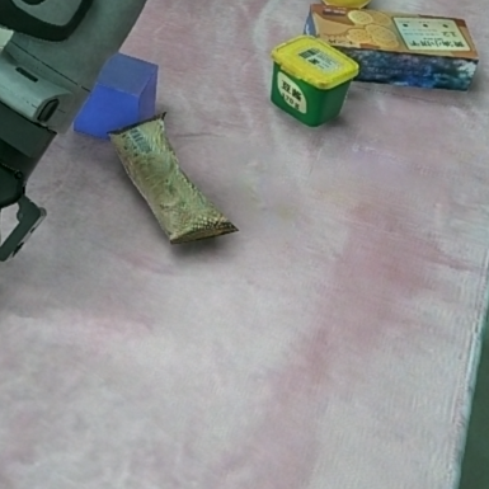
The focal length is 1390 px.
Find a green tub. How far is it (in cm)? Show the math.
Position in the image: (306, 95)
Edges: (271, 88), (342, 104)
Size in the image = sqrt((342 - 271)^2 + (104 - 88)^2) = 73 px
Actual size ≈ 8.4 cm
Depth = focal length * actual size / size in the image = 1390 * 8.4 / 73 = 159.9 cm
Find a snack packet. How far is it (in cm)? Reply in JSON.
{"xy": [175, 216], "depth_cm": 140.5}
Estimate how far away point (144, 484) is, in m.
1.166
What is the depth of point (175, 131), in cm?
156.3
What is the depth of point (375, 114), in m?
1.640
